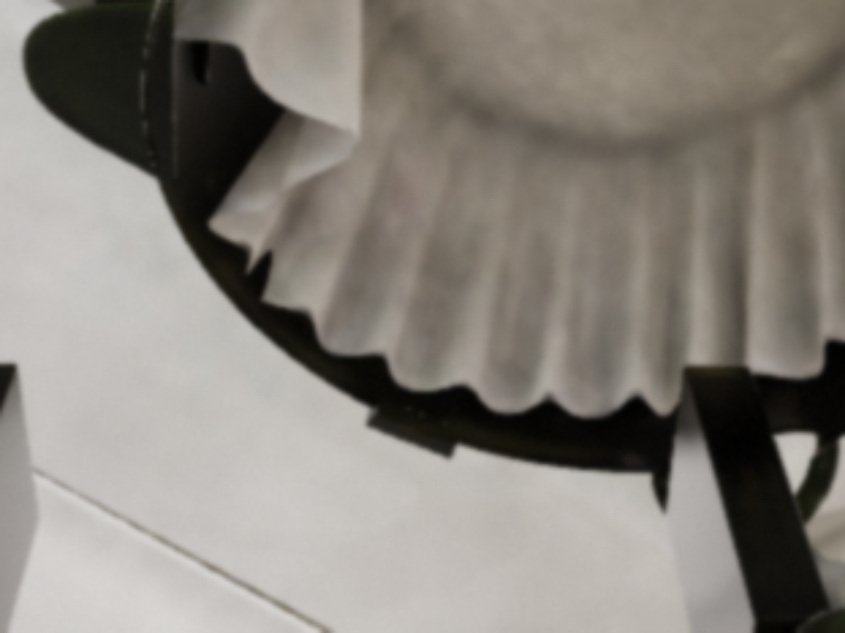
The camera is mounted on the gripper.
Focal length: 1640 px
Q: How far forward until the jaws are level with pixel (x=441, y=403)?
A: Roughly 8.0 centimetres.
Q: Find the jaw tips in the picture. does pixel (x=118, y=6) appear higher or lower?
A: Higher.
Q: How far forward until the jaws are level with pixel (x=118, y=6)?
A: Roughly 6.4 centimetres.
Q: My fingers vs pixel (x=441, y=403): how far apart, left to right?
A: 1.3 centimetres to the right.
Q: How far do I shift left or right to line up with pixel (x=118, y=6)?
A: 3.3 centimetres to the left.
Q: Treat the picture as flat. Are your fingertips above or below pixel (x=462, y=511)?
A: Above.
